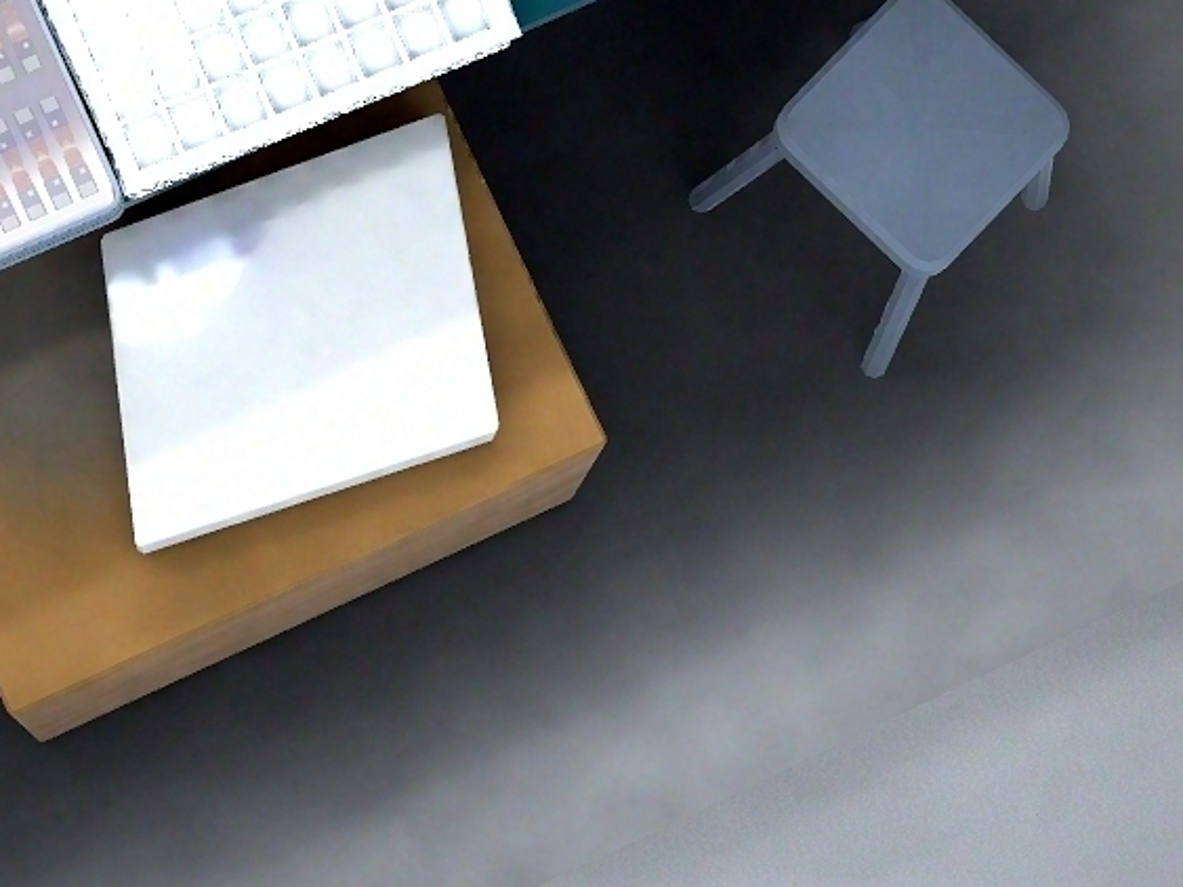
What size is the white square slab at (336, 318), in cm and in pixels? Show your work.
Actual size ≈ 43.2 cm
Edges: (117, 390), (472, 274)
Size in pixels = √((472 − 117)² + (390 − 274)²) = 373 px
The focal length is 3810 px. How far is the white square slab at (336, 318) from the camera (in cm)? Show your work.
Distance from the camera = focal length × actual size ÷ size in pixels = 3810 × 43.2 ÷ 373 = 441.3 cm
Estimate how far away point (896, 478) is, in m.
5.066
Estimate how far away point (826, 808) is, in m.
4.992
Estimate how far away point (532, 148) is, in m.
5.096
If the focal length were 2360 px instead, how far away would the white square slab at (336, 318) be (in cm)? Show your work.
Distance from the camera = focal length × actual size ÷ size in pixels = 2360 × 43.2 ÷ 373 = 273.3 cm
